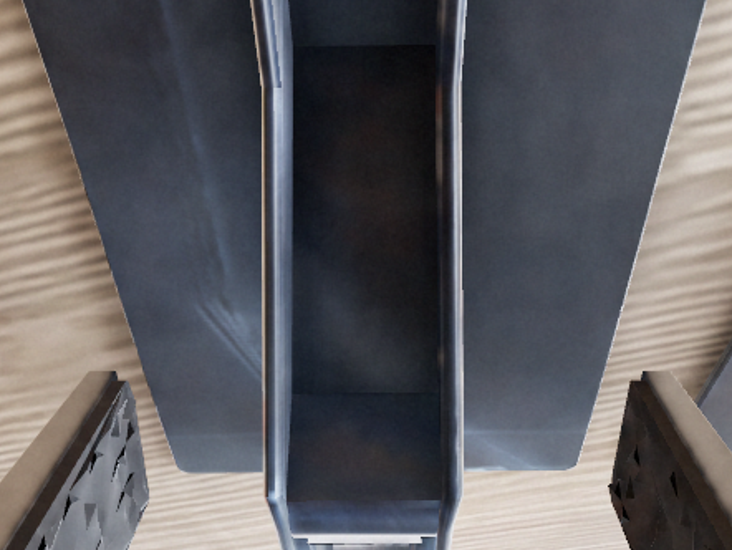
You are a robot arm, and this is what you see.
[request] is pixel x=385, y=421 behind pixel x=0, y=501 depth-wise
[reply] yep
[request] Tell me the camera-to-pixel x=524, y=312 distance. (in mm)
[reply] 164 mm
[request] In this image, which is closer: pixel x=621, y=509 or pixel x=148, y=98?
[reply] pixel x=621, y=509
